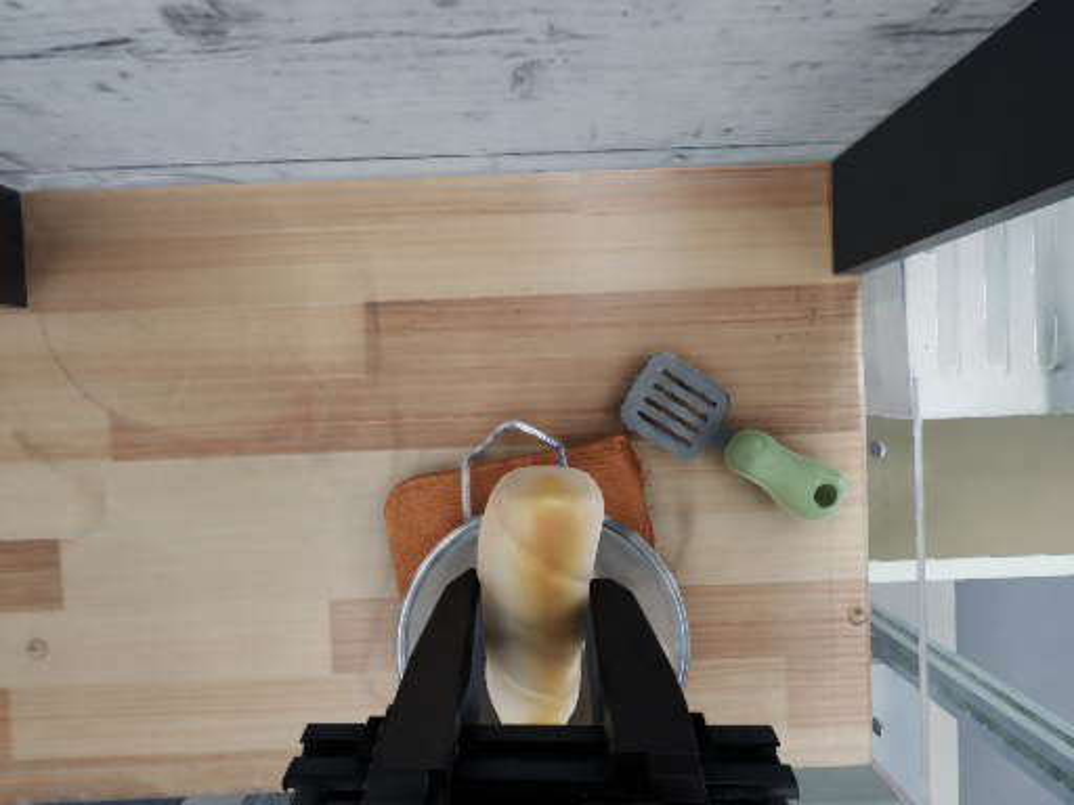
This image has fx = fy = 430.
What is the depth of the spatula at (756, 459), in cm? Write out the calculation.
Actual size ≈ 8.5 cm
Edges: (633, 380), (834, 510)
Apparent size = √((834 - 633)² + (510 - 380)²) = 239 px
Distance from the camera = focal length × actual size / apparent size = 430 × 8.5 / 239 = 15.3 cm
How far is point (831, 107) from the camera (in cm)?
13.8
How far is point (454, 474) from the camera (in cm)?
16.8
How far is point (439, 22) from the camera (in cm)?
10.1
